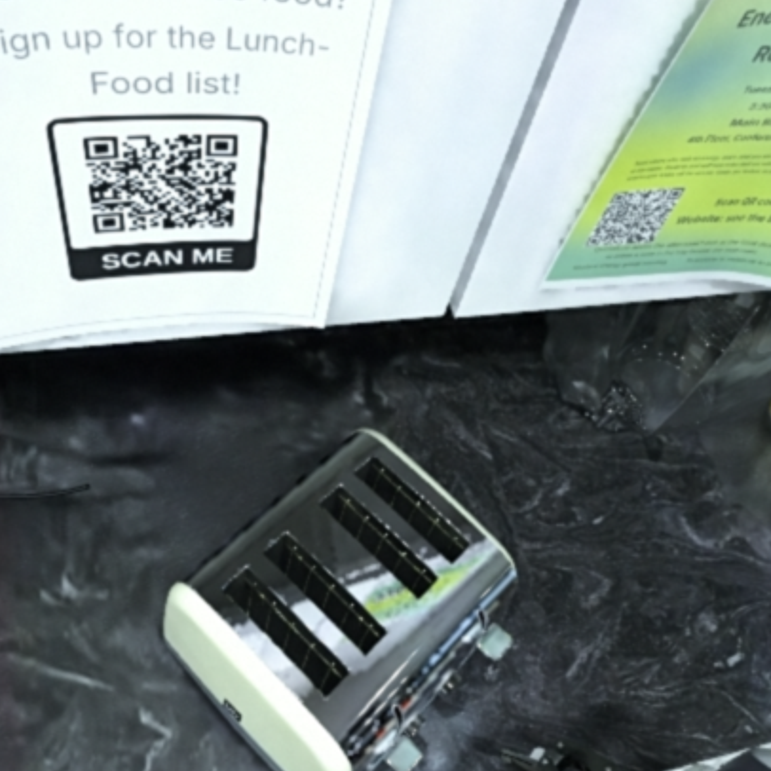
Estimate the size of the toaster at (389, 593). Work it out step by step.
True size ≈ 30.5 cm
Edge pixels: (235, 729), (474, 519)
Size in the image = sqrt((474 - 235)^2 + (729 - 519)^2) = 318 px
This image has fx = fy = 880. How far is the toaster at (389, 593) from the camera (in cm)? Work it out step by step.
Distance = focal length * true size / size in the image = 880 * 30.5 / 318 = 84.4 cm
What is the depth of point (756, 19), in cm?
45.9
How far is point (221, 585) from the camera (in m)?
0.777
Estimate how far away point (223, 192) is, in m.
0.474
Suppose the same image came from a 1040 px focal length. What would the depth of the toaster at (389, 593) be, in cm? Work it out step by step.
Distance = focal length * true size / size in the image = 1040 * 30.5 / 318 = 99.7 cm
